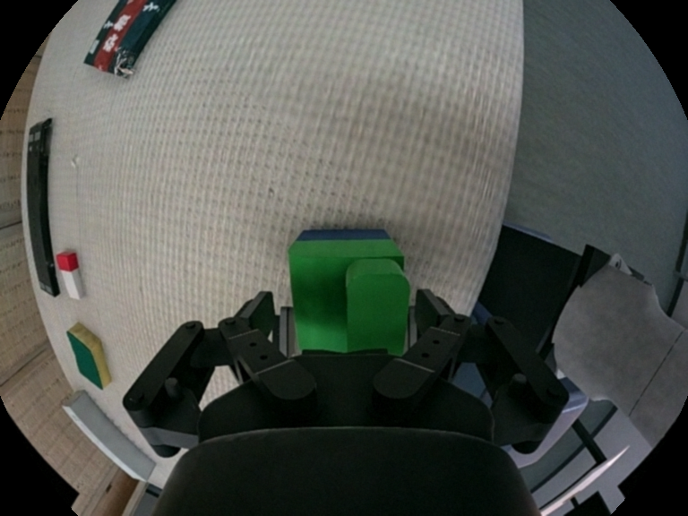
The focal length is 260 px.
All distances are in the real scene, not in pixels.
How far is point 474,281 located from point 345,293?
0.449 feet

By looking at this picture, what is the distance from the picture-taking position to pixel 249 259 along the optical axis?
0.206 meters

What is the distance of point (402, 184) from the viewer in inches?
7.27

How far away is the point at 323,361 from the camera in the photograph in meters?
0.080

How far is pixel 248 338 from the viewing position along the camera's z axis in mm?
83

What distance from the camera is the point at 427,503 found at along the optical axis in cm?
1.6

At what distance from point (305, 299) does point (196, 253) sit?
0.135 metres

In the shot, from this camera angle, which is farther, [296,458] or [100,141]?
[100,141]

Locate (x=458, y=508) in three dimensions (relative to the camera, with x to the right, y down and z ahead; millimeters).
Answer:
(12, 26, 15)

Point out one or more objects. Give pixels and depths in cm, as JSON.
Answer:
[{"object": "long black flat bar", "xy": [55, 283], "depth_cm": 21.4}, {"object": "dark patterned packet", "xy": [123, 73], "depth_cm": 13.8}, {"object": "long grey box", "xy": [137, 460], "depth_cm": 32.6}]

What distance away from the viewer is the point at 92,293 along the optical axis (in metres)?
0.221

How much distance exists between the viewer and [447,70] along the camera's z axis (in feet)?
0.512

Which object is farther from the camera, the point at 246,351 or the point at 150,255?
the point at 150,255

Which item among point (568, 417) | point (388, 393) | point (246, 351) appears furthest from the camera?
point (568, 417)

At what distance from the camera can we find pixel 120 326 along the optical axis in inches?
9.24

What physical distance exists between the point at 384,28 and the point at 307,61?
0.231ft

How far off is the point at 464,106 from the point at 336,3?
14.1 centimetres

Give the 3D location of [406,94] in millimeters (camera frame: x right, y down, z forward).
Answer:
(48, -125, 164)
